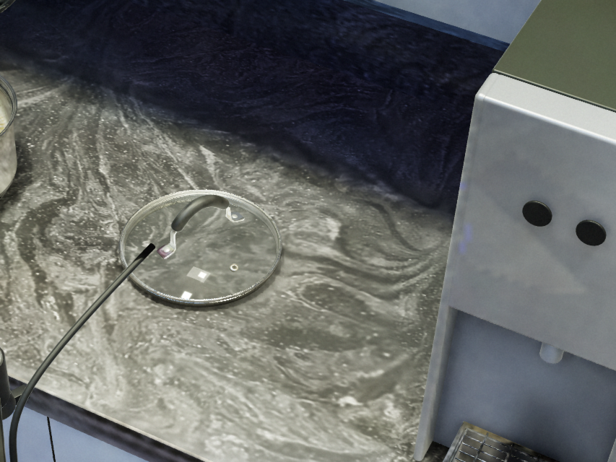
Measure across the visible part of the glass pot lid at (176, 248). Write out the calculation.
True size ≈ 16.7 cm
Edge pixels: (118, 248), (282, 248)
Apparent size = 282 - 118 = 164 px
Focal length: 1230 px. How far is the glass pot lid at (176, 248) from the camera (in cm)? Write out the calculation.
Depth = focal length × true size / apparent size = 1230 × 16.7 / 164 = 125.2 cm
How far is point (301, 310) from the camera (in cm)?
123.2
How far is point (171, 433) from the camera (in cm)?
110.9
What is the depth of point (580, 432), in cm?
103.0
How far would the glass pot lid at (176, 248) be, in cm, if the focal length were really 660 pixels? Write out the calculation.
Depth = focal length × true size / apparent size = 660 × 16.7 / 164 = 67.2 cm
